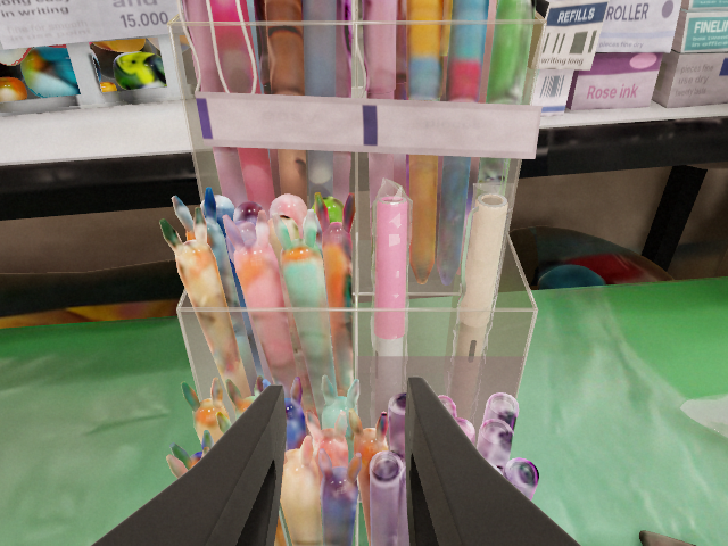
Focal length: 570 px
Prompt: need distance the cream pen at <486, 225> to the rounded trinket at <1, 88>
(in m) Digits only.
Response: 0.357

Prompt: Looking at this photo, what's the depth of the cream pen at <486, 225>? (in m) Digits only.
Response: 0.212

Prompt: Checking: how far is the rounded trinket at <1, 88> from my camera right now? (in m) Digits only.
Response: 0.383

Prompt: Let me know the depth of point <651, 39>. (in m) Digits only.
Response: 0.382

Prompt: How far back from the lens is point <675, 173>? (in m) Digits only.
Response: 1.070

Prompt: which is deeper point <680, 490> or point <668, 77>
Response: point <668, 77>

